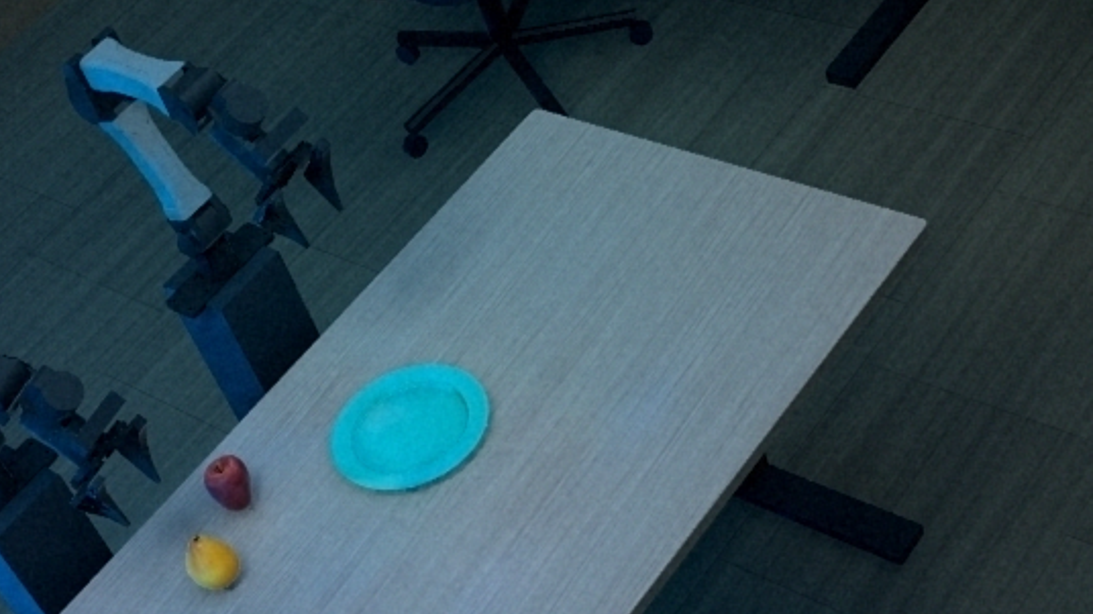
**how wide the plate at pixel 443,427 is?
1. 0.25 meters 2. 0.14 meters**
1

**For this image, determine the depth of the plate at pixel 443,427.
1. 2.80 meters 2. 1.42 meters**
1

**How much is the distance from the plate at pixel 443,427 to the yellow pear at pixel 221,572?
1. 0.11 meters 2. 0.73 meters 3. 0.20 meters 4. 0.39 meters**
4

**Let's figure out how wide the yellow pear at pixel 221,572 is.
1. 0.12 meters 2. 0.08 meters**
2

